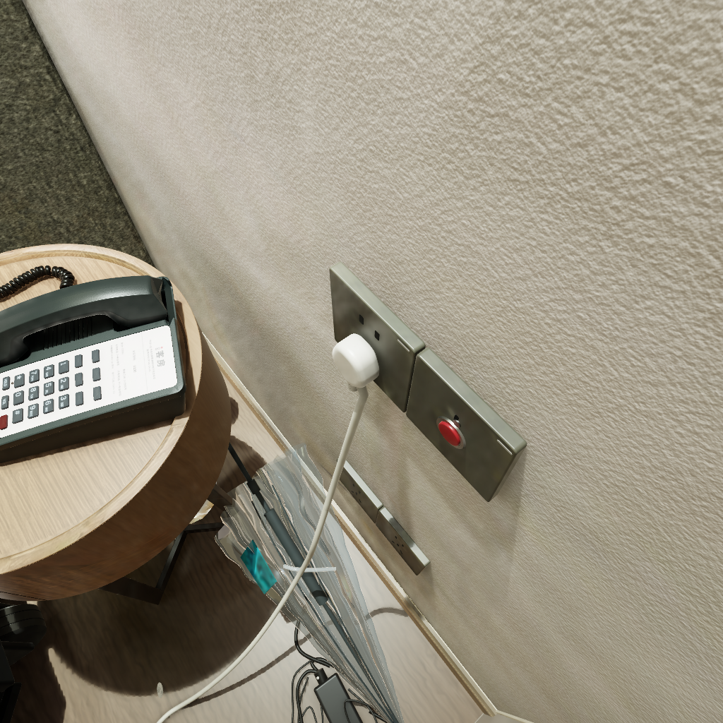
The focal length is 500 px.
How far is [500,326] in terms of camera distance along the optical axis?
233mm

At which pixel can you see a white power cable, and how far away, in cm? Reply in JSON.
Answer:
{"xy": [334, 481], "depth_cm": 51.4}

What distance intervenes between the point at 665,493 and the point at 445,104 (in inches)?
6.95

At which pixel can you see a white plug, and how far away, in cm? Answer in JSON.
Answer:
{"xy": [349, 354], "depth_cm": 34.0}

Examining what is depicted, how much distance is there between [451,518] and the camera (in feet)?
1.467

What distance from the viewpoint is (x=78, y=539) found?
0.456 m

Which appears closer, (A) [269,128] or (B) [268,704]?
(A) [269,128]

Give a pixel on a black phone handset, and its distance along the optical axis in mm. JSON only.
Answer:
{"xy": [119, 299], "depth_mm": 502}

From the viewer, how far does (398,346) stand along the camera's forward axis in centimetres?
31.2

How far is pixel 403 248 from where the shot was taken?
10.35 inches

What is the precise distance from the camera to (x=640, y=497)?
0.220 m

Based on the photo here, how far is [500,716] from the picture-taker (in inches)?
30.23

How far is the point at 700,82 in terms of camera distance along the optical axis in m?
0.118

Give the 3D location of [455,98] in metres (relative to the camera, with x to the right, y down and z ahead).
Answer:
(0.034, -0.094, 0.179)

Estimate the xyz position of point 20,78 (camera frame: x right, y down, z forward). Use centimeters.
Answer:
(-49.7, -41.3, 73.4)

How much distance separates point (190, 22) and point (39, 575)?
19.07 inches

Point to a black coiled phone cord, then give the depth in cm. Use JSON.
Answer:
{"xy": [11, 287], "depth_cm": 59.4}

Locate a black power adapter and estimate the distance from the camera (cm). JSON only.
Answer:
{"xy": [331, 706], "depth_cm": 82.6}

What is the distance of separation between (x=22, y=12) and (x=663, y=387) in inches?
35.56

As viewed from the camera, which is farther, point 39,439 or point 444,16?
point 39,439

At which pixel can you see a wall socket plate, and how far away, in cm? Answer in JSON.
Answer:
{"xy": [401, 375], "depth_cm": 33.4}

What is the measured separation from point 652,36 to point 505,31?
45 millimetres

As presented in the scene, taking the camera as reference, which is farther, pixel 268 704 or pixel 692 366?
pixel 268 704
